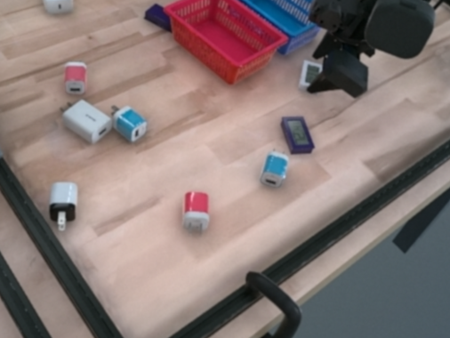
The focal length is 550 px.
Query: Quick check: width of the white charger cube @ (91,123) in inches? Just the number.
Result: 1.6
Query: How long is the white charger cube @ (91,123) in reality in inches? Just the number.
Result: 2.2
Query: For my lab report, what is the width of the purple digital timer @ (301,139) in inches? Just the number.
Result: 1.3
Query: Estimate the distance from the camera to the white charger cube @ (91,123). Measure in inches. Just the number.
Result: 27.3
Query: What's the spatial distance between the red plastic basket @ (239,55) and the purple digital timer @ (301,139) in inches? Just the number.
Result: 7.4
